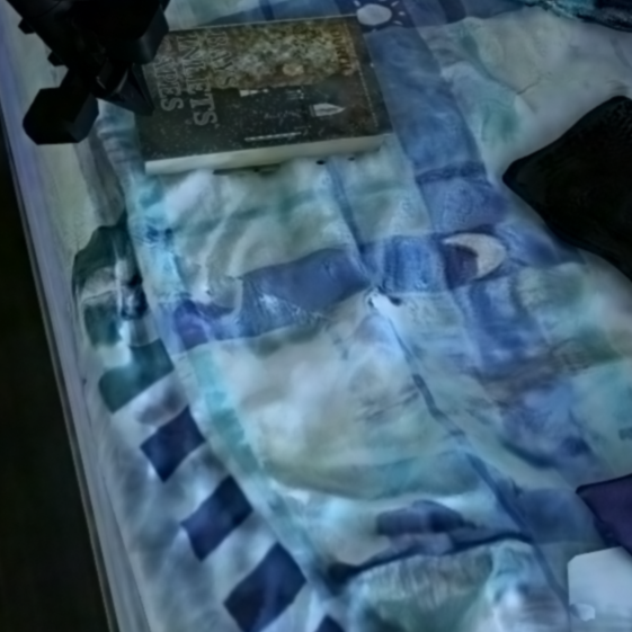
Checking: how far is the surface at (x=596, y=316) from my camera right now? 123 cm.
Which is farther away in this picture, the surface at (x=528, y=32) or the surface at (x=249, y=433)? The surface at (x=528, y=32).
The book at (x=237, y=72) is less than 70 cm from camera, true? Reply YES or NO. NO.
